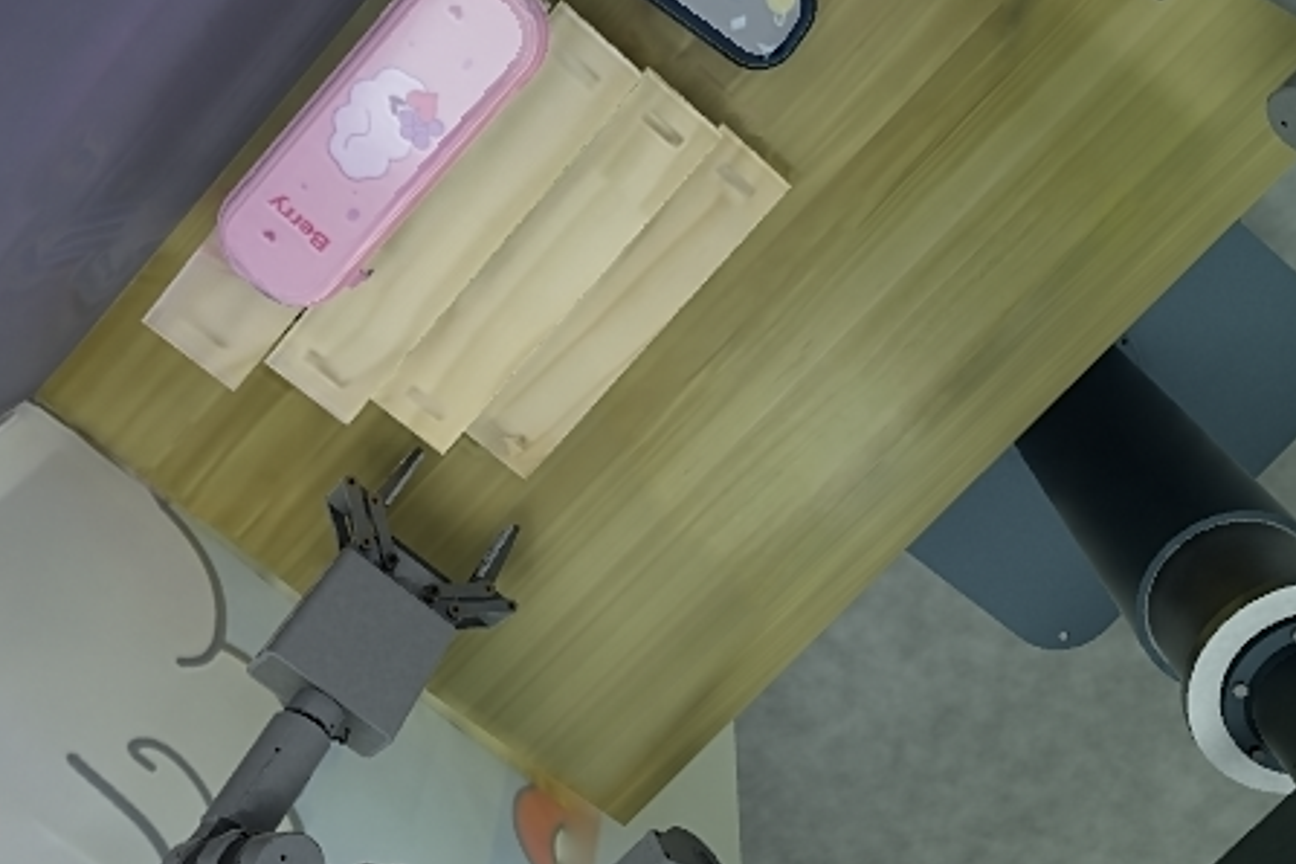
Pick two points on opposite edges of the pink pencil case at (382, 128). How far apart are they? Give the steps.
Physical size: about 7.4 cm
Opposite edges: (327, 81), (440, 177)
Apparent size = sqrt((440 - 327)^2 + (177 - 81)^2) = 148 px
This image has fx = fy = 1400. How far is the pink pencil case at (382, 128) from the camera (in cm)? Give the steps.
Distance from the camera = focal length * physical size / apparent size = 1400 * 7.4 / 148 = 70.0 cm
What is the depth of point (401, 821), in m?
1.07
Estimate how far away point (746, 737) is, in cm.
203.5
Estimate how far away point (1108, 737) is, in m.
2.05
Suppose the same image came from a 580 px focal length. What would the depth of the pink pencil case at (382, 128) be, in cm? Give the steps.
Distance from the camera = focal length * physical size / apparent size = 580 * 7.4 / 148 = 29.0 cm
